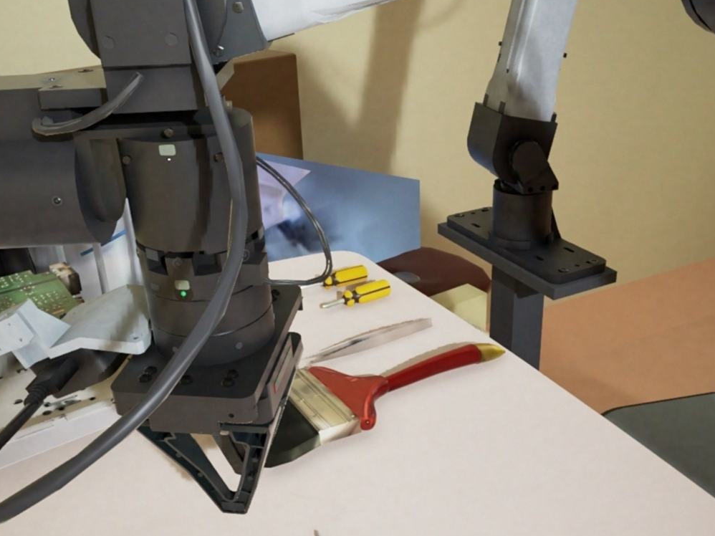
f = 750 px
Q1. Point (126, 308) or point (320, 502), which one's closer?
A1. point (126, 308)

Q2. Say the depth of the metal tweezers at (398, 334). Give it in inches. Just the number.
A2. 26

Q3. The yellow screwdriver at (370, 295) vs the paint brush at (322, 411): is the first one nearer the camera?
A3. no

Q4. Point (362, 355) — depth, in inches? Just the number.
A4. 25

